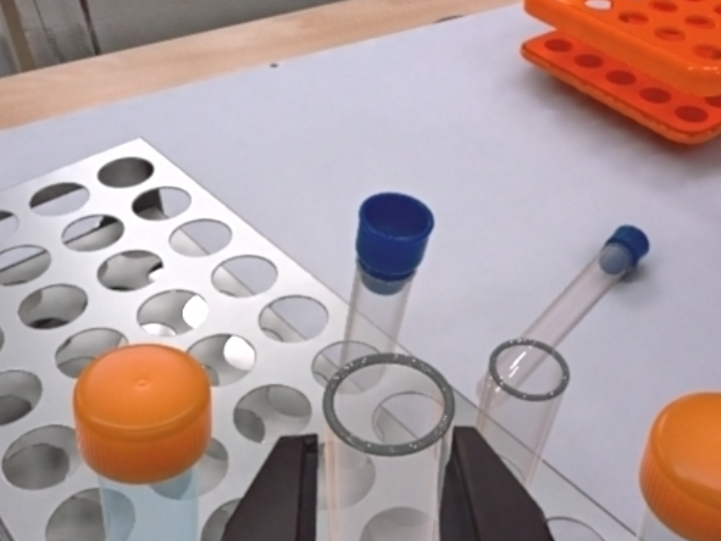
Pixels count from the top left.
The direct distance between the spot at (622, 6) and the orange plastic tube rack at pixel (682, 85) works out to 6.6 cm.
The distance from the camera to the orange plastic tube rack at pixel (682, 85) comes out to 38.9 cm.
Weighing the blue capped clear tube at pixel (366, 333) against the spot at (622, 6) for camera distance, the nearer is the blue capped clear tube at pixel (366, 333).
